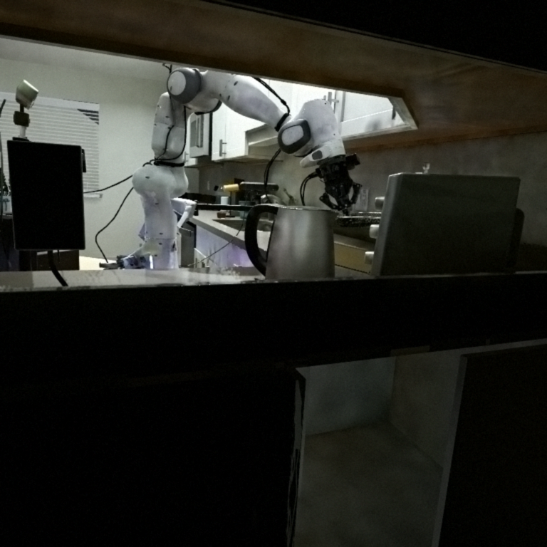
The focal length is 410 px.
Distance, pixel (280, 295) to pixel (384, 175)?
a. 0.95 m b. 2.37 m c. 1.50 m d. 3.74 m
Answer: c. 1.50 m
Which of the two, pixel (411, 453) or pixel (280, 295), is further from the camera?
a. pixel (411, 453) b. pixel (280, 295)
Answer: a. pixel (411, 453)
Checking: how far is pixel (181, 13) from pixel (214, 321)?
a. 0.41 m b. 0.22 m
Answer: a. 0.41 m
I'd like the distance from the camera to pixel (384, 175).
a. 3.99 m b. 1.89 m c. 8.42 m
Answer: b. 1.89 m
